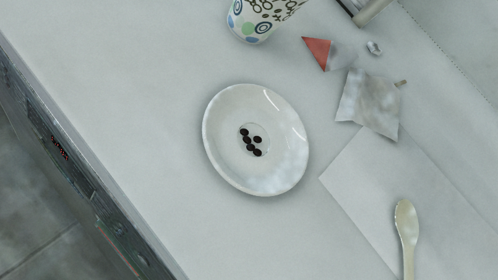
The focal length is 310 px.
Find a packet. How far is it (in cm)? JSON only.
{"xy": [329, 62], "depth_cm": 42.6}
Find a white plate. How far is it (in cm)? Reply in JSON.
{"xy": [260, 112], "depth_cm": 34.5}
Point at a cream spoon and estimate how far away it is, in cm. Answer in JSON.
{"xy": [407, 223], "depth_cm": 36.2}
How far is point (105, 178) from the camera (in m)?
0.278
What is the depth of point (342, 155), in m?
0.369
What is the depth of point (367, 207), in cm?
35.2
